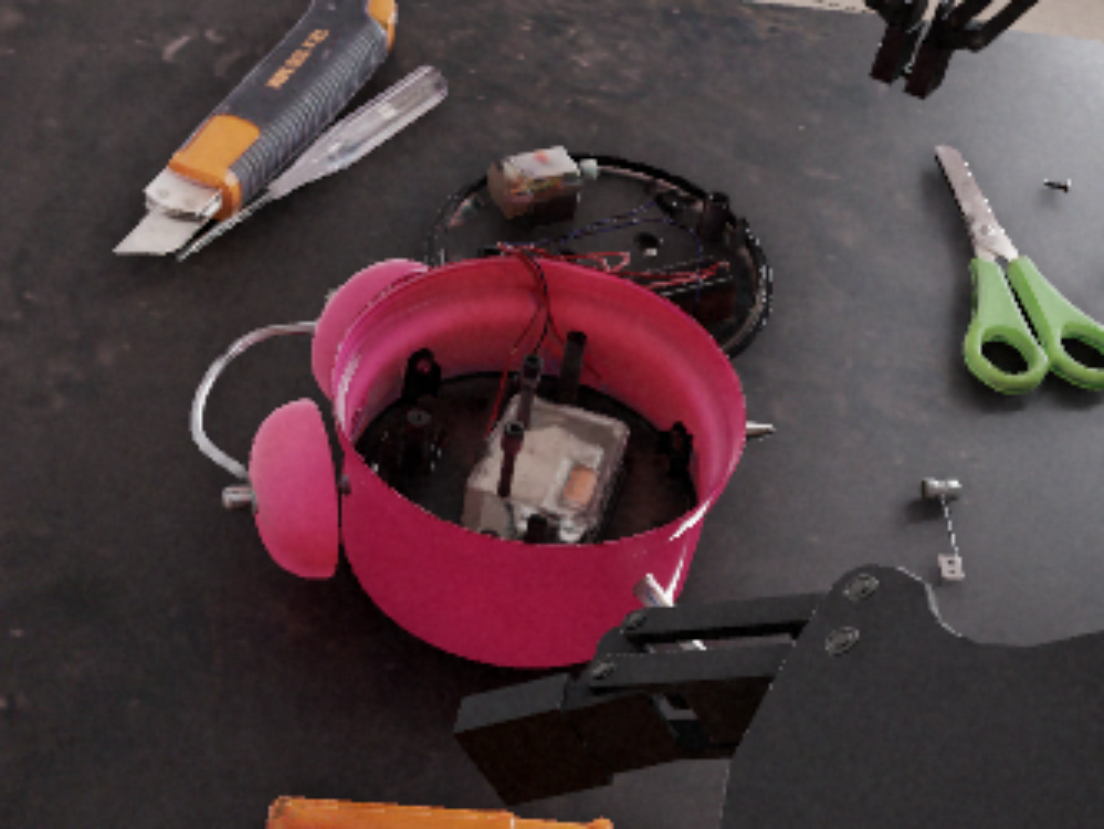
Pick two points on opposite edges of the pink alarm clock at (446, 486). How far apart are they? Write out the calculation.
Actual size ≈ 12.0 cm
Edges: (383, 610), (563, 259)
Apparent size = √((563 − 383)² + (610 − 259)²) = 394 px
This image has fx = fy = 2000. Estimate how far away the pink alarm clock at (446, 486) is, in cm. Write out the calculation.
Distance = focal length × actual size ÷ apparent size = 2000 × 12.0 ÷ 394 = 60.9 cm
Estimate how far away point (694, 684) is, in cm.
29.5
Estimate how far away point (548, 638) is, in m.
0.548
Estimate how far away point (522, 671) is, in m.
0.560
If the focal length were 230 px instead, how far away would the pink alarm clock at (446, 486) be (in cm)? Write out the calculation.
Distance = focal length × actual size ÷ apparent size = 230 × 12.0 ÷ 394 = 7.0 cm
